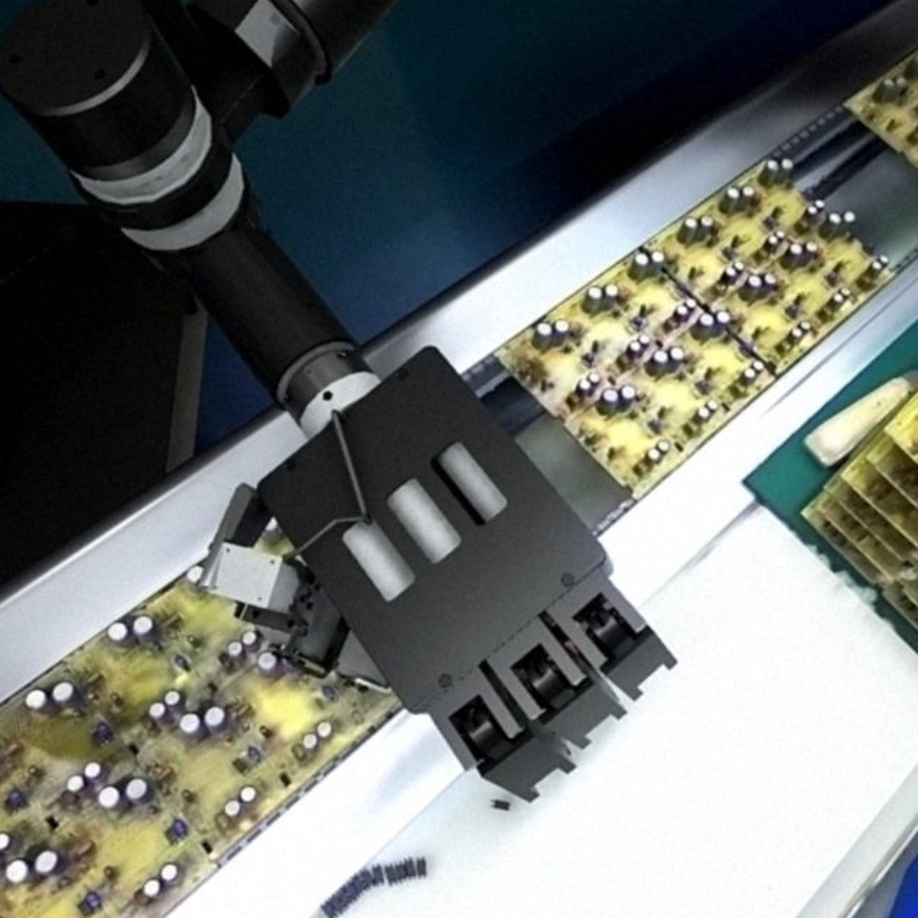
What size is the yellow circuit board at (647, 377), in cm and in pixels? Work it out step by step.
Real size ≈ 14.6 cm
Endpoints: (575, 294), (704, 443)
Apparent size = √((704 − 575)² + (443 − 294)²) = 197 px
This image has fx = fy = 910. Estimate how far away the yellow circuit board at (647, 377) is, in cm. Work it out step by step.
Distance = focal length × real size ÷ apparent size = 910 × 14.6 ÷ 197 = 67.4 cm
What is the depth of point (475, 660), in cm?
37.7
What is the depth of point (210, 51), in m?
0.432
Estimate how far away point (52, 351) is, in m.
1.050
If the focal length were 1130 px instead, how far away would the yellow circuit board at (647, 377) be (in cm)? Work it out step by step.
Distance = focal length × real size ÷ apparent size = 1130 × 14.6 ÷ 197 = 83.7 cm
